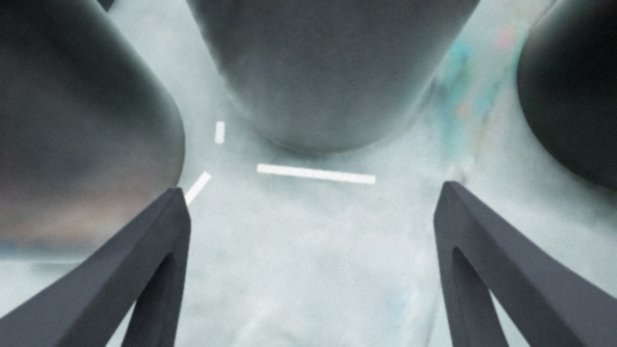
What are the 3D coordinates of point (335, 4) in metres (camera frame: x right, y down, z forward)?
(0.005, -0.033, 0.083)

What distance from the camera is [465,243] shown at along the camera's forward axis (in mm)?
85

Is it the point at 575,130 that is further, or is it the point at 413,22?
the point at 575,130

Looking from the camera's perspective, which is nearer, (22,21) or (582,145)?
(22,21)

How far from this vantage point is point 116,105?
121 millimetres

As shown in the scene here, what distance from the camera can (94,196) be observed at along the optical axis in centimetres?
12.8

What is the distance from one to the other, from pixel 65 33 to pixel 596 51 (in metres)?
0.16

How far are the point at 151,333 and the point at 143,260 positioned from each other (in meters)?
0.02

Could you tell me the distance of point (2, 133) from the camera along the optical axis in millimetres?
86

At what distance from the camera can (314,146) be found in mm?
175

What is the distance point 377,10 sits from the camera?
0.09m

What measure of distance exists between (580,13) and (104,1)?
19.6 cm

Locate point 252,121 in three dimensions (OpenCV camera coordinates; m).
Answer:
(-0.024, -0.022, 0.179)

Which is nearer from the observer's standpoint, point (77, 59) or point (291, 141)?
point (77, 59)

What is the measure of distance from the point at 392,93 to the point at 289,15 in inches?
2.13

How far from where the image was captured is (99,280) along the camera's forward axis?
0.07 m

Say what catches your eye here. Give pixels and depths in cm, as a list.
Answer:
- white rod [201, 183]: 18.0 cm

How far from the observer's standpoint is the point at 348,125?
0.15 m
